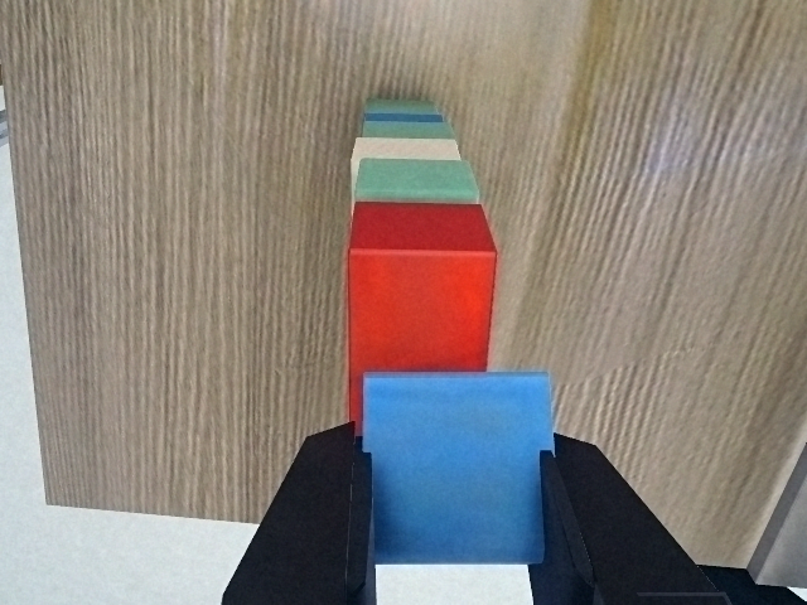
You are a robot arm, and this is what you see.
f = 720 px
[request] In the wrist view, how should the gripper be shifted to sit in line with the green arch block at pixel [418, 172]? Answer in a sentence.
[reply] To aim the arm at the green arch block at pixel [418, 172], jog it 5 mm to the left and 31 mm up.
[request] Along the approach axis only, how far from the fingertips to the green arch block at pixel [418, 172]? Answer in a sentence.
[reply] The gripper's remaining advance to be level with the green arch block at pixel [418, 172] is 80 mm.
